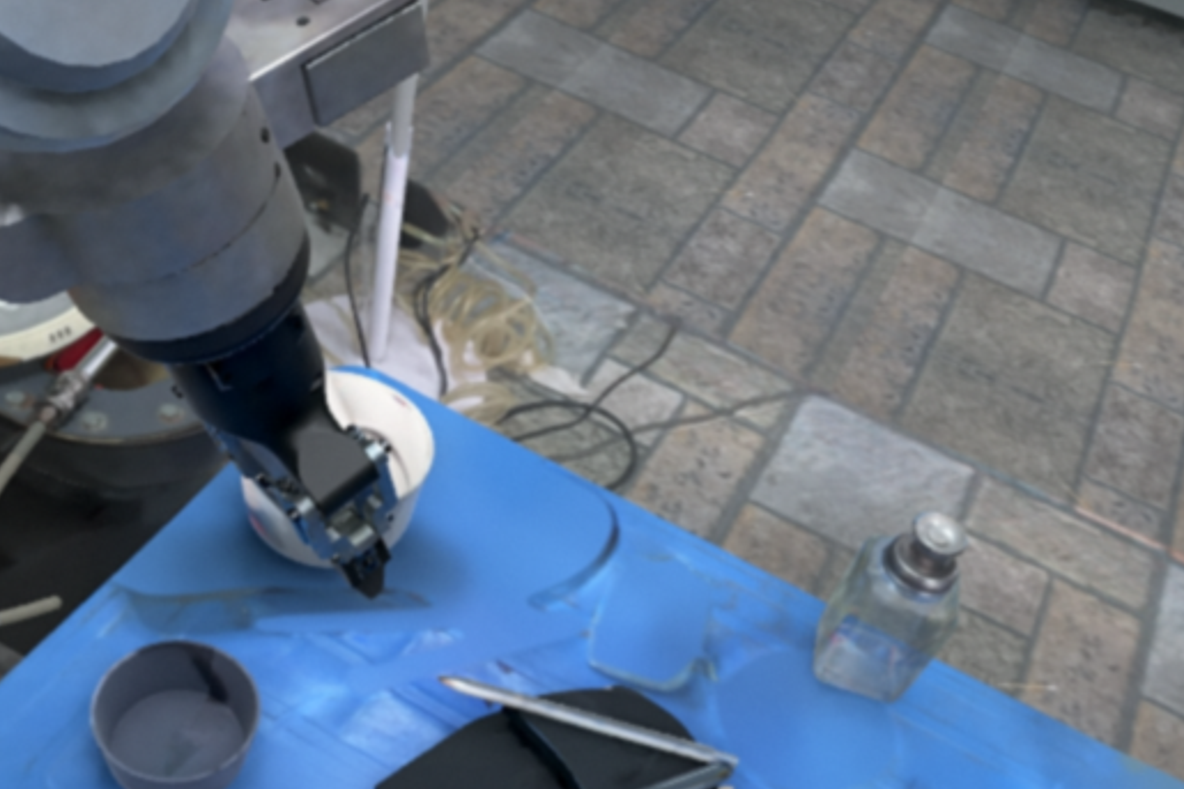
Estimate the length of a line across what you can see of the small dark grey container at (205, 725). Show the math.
Physical size ~ 8.0 cm
Opposite edges: (105, 757), (254, 683)
Apparent size = sqrt((254 - 105)**2 + (757 - 683)**2) = 166 px
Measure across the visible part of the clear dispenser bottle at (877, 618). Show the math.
Physical size ~ 6.9 cm
Opposite edges: (832, 595), (938, 650)
Apparent size = sqrt((938 - 832)**2 + (650 - 595)**2) = 119 px
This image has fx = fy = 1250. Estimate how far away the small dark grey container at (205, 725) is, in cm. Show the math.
Distance from the camera = focal length * physical size / apparent size = 1250 * 8.0 / 166 = 60.2 cm
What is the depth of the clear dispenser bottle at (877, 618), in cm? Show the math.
Distance from the camera = focal length * physical size / apparent size = 1250 * 6.9 / 119 = 72.5 cm
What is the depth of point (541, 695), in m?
0.658
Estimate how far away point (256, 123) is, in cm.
32.8
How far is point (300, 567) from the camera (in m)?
0.712
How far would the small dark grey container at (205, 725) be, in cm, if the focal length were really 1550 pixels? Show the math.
Distance from the camera = focal length * physical size / apparent size = 1550 * 8.0 / 166 = 74.7 cm
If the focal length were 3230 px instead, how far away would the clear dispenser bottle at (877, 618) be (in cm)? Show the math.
Distance from the camera = focal length * physical size / apparent size = 3230 * 6.9 / 119 = 187.3 cm
